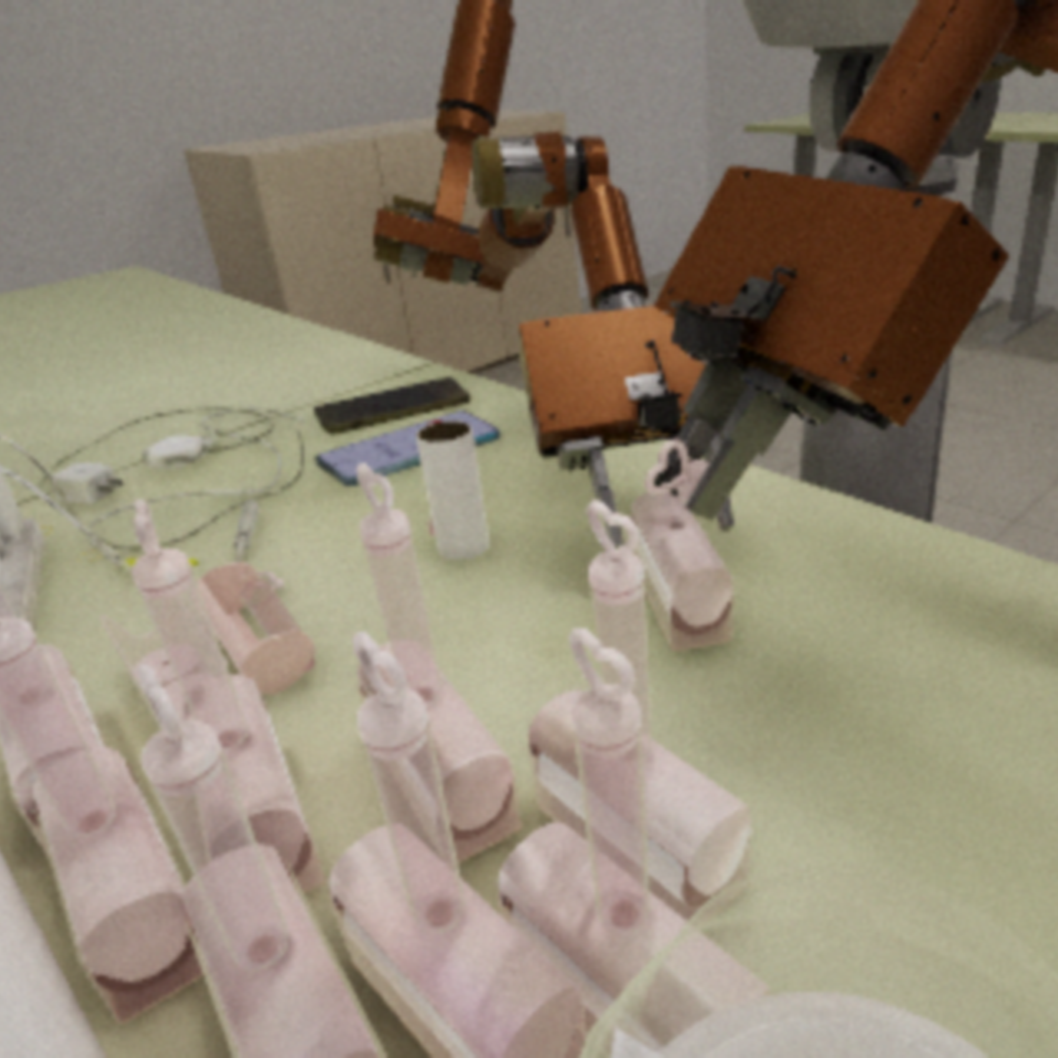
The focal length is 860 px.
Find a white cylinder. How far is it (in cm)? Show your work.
Location: (467, 517)
Opposite edges: (442, 423), (464, 558)
Size in pixels = sqrt((464 - 442)^2 + (558 - 423)^2) = 137 px
Real size ≈ 10.5 cm
Depth = focal length * real size / size in pixels = 860 * 10.5 / 137 = 65.9 cm
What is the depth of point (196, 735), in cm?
27.1
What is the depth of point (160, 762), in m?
0.26
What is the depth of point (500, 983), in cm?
30.7
